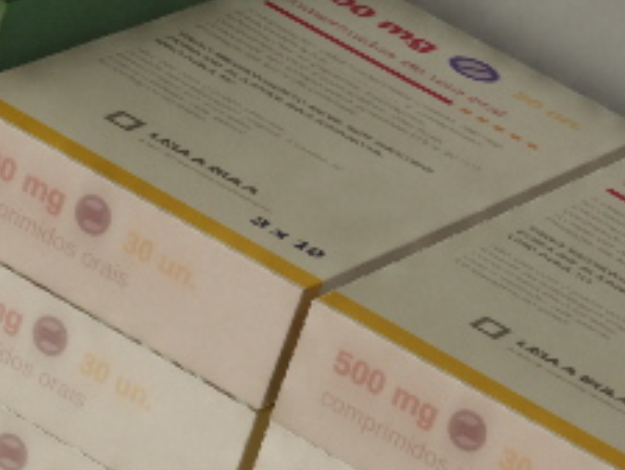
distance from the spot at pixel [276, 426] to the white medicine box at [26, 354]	5 cm
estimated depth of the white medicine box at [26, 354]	85 cm
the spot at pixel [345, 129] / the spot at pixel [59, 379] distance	7 cm
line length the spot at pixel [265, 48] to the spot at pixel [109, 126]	6 cm
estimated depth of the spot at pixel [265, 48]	90 cm
